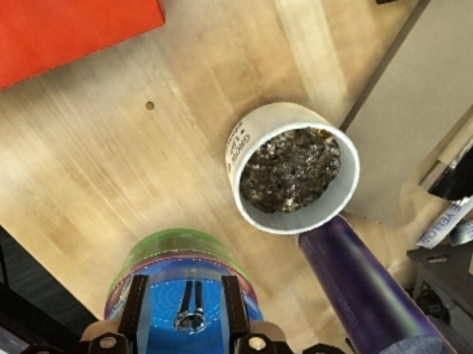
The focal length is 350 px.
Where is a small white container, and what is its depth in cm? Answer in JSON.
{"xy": [257, 134], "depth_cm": 21.4}
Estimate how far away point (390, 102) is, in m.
0.25
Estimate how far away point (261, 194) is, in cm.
25.0
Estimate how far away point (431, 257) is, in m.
0.32
